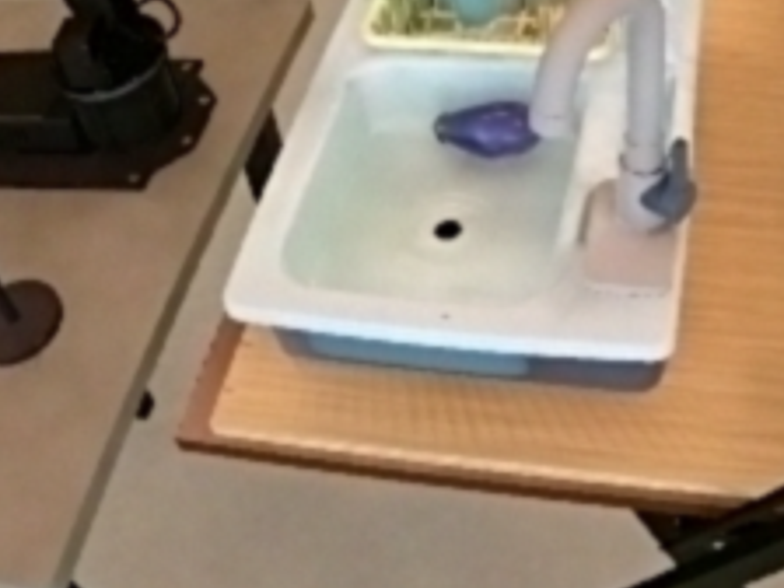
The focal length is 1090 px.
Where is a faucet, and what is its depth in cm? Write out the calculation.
Pixel: (649, 260)
Edges: (588, 233), (674, 245)
Span in pixels = sqrt((674 - 588)^2 + (245 - 233)^2) = 87 px
True span ≈ 5.0 cm
Depth = focal length * true span / span in pixels = 1090 * 5.0 / 87 = 62.6 cm
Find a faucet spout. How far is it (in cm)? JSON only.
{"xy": [582, 26], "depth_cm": 46.8}
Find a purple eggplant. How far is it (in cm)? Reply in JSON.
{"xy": [512, 131], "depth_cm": 71.9}
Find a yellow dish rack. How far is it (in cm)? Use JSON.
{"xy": [390, 40], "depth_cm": 74.6}
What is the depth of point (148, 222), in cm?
80.7
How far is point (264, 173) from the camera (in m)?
1.099
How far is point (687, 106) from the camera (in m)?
0.693
